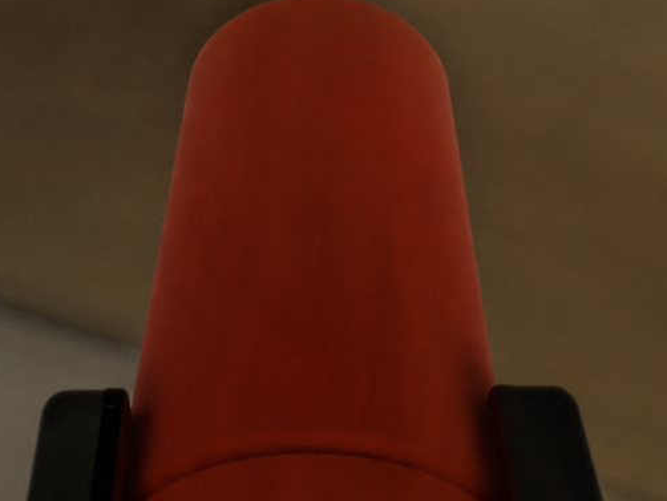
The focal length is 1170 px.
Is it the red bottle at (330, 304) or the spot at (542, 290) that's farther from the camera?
spot at (542, 290)

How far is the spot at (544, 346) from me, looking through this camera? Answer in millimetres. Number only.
230

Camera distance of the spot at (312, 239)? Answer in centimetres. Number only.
10.6

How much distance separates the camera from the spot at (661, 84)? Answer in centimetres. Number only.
19.3

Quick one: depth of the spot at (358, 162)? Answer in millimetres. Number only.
117

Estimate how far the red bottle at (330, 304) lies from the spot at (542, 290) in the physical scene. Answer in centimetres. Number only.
12.8

